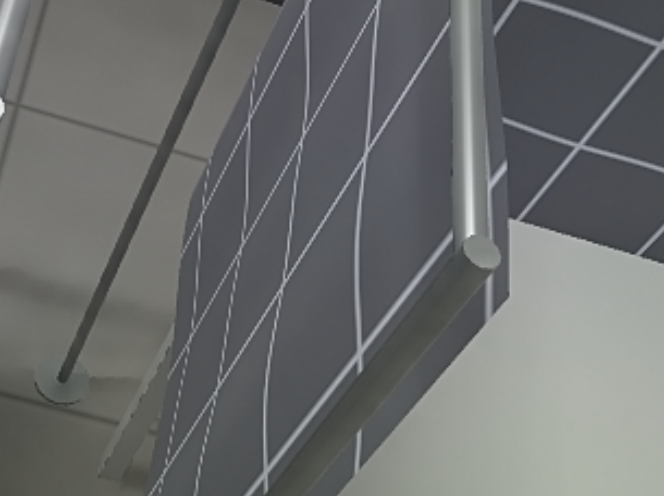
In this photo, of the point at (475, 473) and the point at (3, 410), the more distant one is the point at (3, 410).
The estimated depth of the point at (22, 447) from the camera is 2.0 metres.
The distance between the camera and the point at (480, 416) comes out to 1.4 metres.
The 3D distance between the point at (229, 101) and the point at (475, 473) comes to 1.4 metres.
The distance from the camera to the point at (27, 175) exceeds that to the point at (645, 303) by 0.7 metres.
